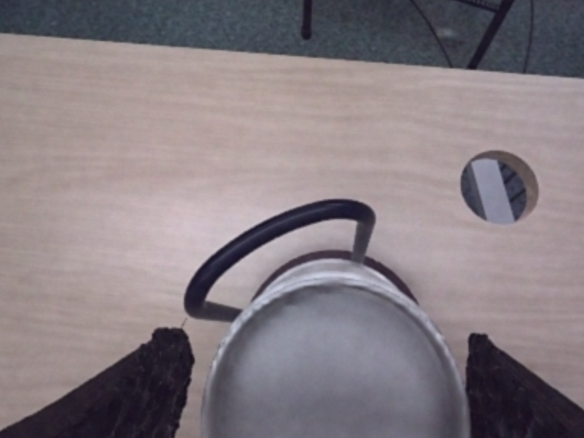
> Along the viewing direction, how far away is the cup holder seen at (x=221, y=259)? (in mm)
About 116 millimetres from the camera.
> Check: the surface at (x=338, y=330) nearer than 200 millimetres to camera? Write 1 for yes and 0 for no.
1
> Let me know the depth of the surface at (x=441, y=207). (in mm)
244 millimetres from the camera.
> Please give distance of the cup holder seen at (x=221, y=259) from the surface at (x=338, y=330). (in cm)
Roughly 4.1 centimetres in a straight line.
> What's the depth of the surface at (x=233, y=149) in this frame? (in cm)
Estimated at 26.6 centimetres.
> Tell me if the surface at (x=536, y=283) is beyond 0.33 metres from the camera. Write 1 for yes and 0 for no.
0
